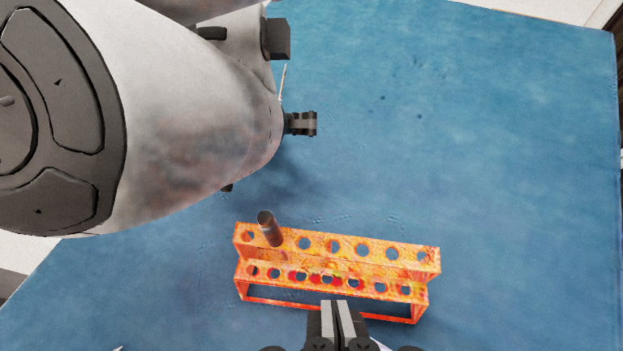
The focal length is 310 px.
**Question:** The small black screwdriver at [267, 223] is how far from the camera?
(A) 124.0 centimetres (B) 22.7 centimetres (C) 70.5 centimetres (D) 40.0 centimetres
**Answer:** B

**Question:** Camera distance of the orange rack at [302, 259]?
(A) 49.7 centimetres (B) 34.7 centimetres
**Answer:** B

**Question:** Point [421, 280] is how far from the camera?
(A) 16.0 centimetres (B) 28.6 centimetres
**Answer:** B

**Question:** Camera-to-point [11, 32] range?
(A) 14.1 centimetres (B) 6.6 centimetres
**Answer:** B

